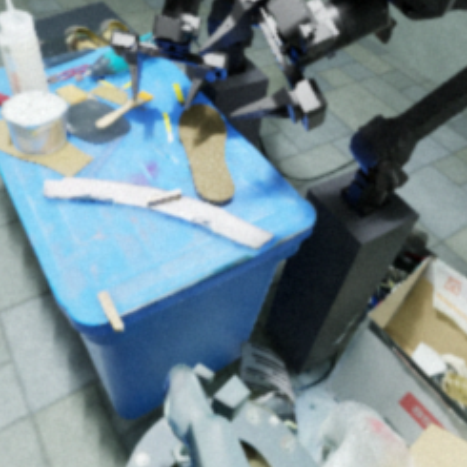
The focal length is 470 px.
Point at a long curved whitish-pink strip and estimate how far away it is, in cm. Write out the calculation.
Location: (86, 187)
Edges: (55, 181), (274, 235)
Apparent size = √((274 − 55)² + (235 − 181)²) = 226 px
Real size ≈ 35.6 cm
Depth = focal length × real size ÷ apparent size = 470 × 35.6 ÷ 226 = 74.0 cm
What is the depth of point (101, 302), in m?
0.61
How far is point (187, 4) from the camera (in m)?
0.74
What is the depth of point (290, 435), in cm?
63.5
